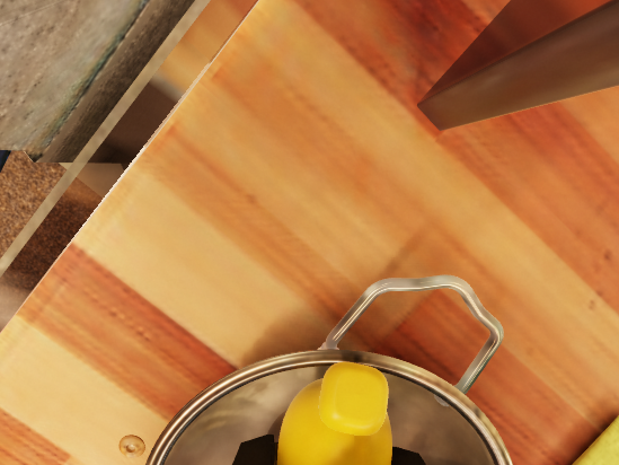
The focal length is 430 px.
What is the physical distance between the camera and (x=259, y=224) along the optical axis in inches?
4.81

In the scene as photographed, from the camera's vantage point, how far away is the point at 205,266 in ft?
0.408

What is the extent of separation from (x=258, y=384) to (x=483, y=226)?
0.259ft

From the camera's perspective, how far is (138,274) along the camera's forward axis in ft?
0.409

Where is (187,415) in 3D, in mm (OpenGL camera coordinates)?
(-29, -43, -100)

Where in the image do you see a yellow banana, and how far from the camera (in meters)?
[332, 435], 0.091 meters

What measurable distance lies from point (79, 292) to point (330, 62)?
0.097 metres

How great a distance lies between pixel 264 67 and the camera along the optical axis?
0.375 feet

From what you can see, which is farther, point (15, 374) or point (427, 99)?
point (15, 374)

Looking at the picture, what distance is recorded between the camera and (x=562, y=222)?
123 mm

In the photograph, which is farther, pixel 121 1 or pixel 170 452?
pixel 121 1

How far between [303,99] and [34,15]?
0.218 ft

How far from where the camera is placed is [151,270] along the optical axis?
0.409 feet

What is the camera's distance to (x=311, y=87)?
11.5 centimetres

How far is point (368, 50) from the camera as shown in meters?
0.114

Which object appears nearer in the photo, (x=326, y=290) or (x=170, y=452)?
(x=170, y=452)

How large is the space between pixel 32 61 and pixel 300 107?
0.070 meters

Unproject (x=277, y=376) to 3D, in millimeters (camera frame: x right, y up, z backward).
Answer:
(-9, -42, -124)
